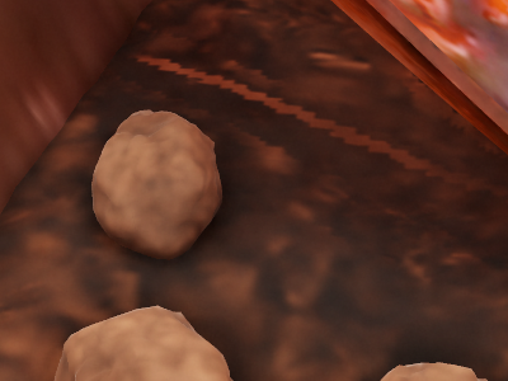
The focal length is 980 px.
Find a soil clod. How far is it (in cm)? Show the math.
Pixel: (135, 174)
Edge pixels: (126, 247), (189, 122)
Size in pixels = √((189 − 126)² + (247 − 122)²) = 140 px
Actual size ≈ 2.1 cm
Distance from the camera = focal length × actual size ÷ size in pixels = 980 × 2.1 ÷ 140 = 14.7 cm
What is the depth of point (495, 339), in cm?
13.9
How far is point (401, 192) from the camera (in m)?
0.165
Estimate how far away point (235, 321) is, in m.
0.138
